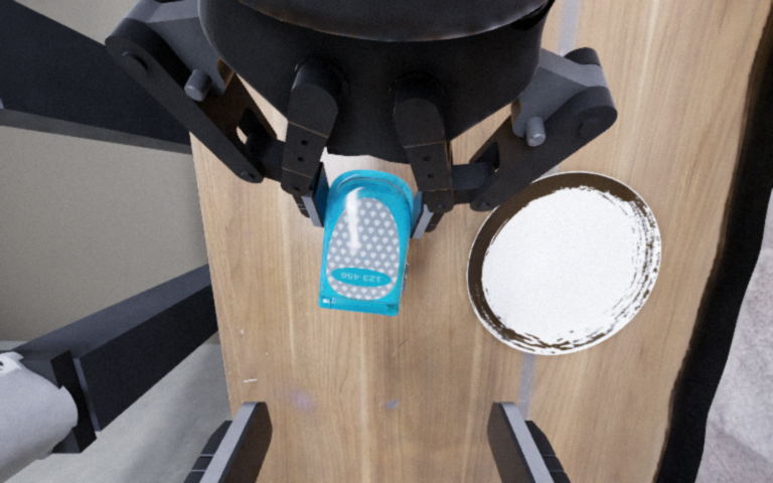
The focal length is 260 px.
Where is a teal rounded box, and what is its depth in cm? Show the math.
Pixel: (362, 202)
Endpoints: (360, 312), (372, 170)
Apparent size = √((372 - 360)² + (312 - 170)²) = 143 px
Actual size ≈ 8.6 cm
Distance from the camera = focal length × actual size / apparent size = 260 × 8.6 / 143 = 15.6 cm
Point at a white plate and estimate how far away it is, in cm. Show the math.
Pixel: (585, 285)
Endpoints: (481, 322), (648, 205)
Apparent size = √((648 - 481)² + (322 - 205)²) = 204 px
Actual size ≈ 26.4 cm
Distance from the camera = focal length × actual size / apparent size = 260 × 26.4 / 204 = 33.6 cm
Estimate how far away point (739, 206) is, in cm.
33.8
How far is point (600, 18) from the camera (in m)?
0.301
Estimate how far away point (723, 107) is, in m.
0.321
